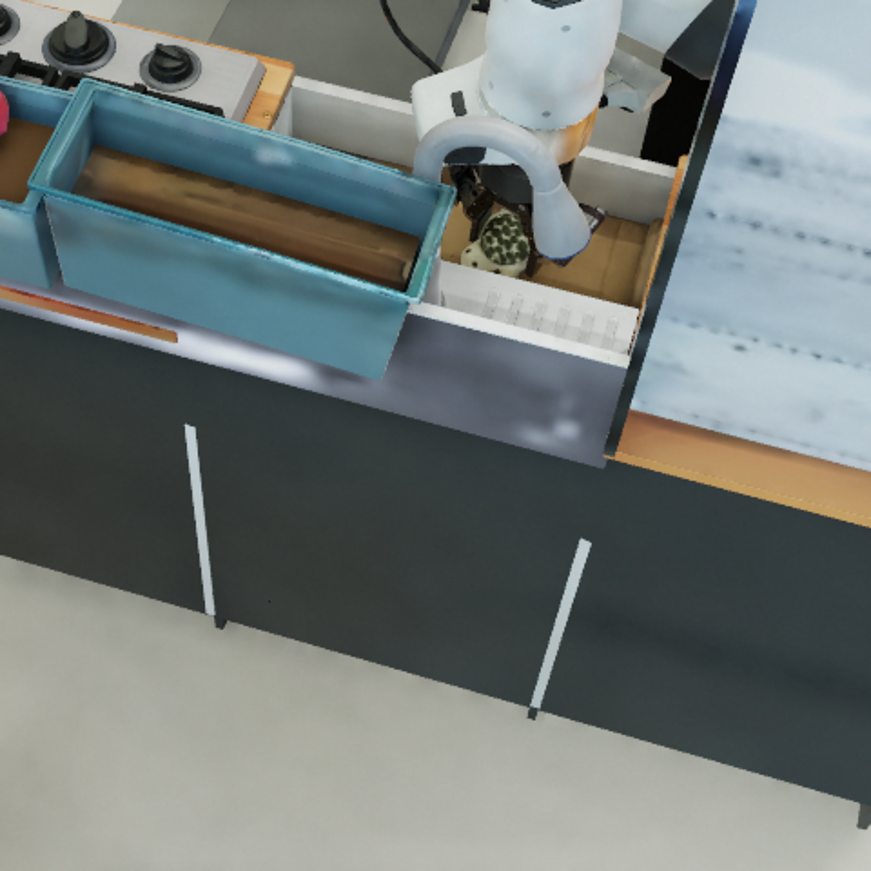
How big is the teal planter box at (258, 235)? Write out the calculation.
Physical span ≈ 26.3 cm
Opposite edges: (34, 168), (426, 286)
Apparent span = √((426 − 34)² + (286 − 168)²) = 409 px
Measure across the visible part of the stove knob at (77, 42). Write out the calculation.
Physical span ≈ 4.6 cm
Opposite edges: (59, 61), (97, 23)
Apparent span = √((97 − 59)² + (61 − 23)²) = 54 px
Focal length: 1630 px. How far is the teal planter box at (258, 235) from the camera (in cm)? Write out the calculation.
Depth = focal length × physical span ÷ apparent span = 1630 × 26.3 ÷ 409 = 104.8 cm
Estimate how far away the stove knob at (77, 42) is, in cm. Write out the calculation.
Depth = focal length × physical span ÷ apparent span = 1630 × 4.6 ÷ 54 = 138.9 cm
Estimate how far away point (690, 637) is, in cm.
139.3
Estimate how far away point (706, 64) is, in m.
1.09
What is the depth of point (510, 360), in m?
1.11
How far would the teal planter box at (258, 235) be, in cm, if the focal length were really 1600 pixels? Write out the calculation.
Depth = focal length × physical span ÷ apparent span = 1600 × 26.3 ÷ 409 = 102.9 cm
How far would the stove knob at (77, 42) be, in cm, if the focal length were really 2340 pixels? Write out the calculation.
Depth = focal length × physical span ÷ apparent span = 2340 × 4.6 ÷ 54 = 199.3 cm
